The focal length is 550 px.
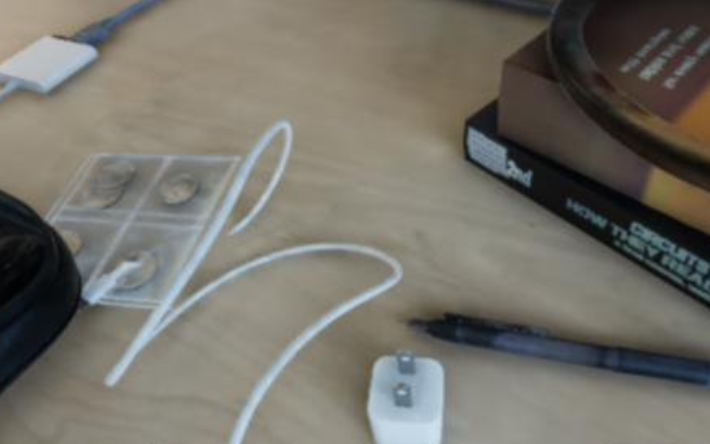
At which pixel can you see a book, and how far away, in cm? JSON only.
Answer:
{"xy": [673, 257], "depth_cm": 23.0}

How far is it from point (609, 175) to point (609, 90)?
0.052m

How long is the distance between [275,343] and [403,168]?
0.127 meters

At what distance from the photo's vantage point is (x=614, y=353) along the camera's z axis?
0.215 metres

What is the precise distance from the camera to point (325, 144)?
13.57 inches

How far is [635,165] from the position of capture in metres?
0.230

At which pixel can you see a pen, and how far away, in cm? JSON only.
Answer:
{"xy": [474, 327], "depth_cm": 23.2}

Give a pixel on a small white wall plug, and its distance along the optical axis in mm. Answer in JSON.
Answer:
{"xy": [405, 399], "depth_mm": 190}

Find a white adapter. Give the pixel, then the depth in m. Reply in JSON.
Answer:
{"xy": [41, 64], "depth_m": 0.436}

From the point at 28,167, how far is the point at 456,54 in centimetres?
29.5

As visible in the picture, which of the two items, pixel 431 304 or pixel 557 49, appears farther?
pixel 431 304

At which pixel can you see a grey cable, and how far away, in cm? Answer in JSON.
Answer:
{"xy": [93, 38], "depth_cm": 46.1}

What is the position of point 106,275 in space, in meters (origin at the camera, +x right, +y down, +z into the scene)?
(-0.121, 0.026, 0.283)

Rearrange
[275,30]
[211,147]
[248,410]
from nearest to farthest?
[248,410], [211,147], [275,30]

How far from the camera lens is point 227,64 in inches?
16.68

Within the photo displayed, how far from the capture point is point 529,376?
224 millimetres

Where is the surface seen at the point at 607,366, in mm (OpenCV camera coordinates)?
(103, 59, 216)

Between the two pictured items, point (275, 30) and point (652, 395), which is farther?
point (275, 30)

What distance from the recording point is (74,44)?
1.479 ft

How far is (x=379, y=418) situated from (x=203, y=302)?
119mm

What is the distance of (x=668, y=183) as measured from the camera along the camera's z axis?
0.730ft

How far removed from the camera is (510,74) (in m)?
0.255
